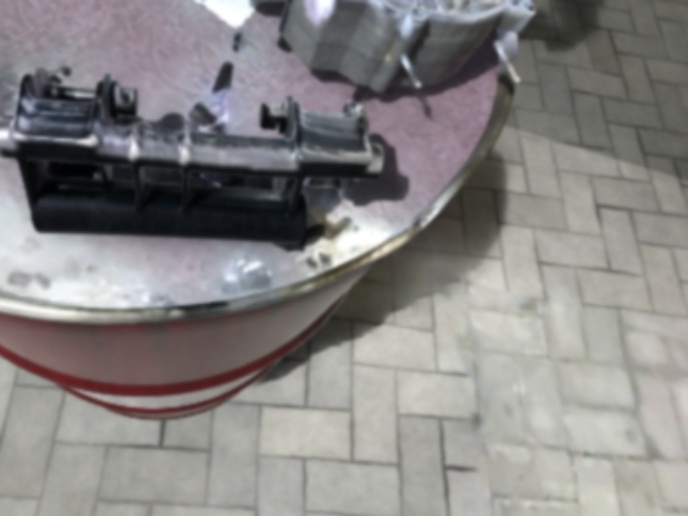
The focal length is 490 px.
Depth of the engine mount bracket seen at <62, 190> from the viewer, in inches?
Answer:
9.4 inches
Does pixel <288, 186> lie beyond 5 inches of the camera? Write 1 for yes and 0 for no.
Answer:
1
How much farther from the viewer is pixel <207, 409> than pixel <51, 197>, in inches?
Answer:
32.2 inches
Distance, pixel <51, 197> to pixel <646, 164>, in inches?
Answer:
73.8 inches
